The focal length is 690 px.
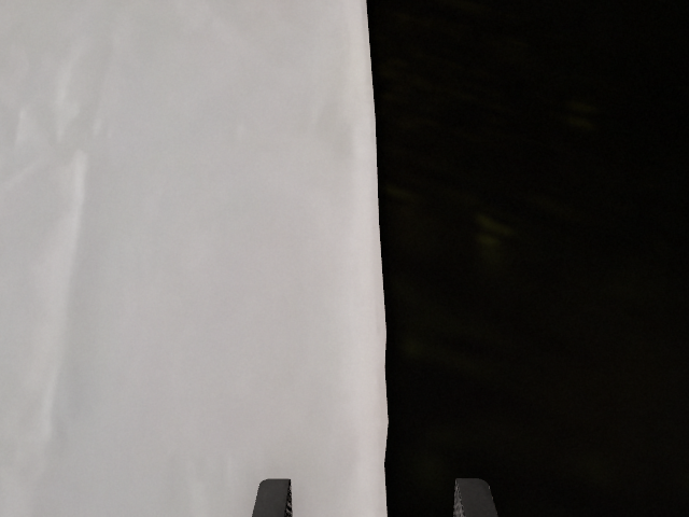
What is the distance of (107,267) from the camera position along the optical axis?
23.3cm

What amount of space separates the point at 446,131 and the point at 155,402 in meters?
0.140

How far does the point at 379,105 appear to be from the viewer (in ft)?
0.859

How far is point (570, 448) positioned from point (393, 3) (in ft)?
0.603

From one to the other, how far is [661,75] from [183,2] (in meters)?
0.191

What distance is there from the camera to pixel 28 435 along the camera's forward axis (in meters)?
0.209

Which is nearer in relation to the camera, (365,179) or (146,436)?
(146,436)

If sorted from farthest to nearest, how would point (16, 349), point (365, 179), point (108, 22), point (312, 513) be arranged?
point (108, 22), point (365, 179), point (16, 349), point (312, 513)

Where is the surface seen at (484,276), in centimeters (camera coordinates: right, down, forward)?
(4.7, 0.6, 23.2)

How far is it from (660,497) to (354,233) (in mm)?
123

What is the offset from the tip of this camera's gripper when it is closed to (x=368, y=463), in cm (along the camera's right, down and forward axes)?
(0.0, -0.3, 3.4)

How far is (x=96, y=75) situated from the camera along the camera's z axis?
0.874ft

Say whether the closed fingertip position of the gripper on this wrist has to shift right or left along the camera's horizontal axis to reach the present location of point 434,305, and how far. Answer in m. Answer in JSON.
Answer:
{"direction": "right", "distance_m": 0.023}

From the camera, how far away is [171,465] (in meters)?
0.205

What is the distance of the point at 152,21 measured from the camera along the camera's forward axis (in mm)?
278

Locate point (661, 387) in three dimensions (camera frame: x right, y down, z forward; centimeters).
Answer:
(9.8, 4.0, 21.6)

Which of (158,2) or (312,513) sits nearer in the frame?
(312,513)

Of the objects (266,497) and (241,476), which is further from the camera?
(241,476)

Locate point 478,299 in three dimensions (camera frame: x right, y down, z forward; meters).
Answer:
(0.044, 0.014, 0.229)

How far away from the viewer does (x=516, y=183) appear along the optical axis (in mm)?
247

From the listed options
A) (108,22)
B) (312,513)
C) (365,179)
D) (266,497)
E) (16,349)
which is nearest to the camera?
(266,497)

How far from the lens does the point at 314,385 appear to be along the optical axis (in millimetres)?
215

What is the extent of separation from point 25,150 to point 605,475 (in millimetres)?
226

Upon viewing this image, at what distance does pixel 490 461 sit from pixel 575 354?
4.4cm

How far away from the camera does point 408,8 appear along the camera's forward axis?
282 millimetres

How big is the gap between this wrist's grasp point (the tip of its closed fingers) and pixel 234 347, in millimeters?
74
